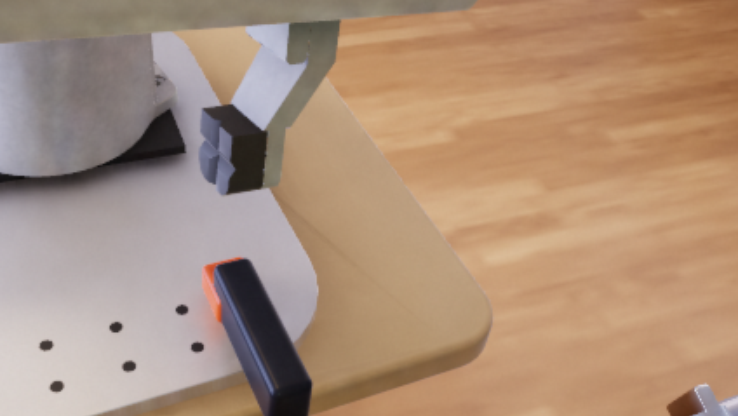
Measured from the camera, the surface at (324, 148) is 70 cm away.
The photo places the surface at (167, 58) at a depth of 74 cm.
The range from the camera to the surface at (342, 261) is 61 cm.
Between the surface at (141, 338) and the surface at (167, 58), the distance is 29 cm.
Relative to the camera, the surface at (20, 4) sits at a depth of 16 cm.
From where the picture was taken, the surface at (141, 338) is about 53 cm away.
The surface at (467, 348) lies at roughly 58 cm from the camera.
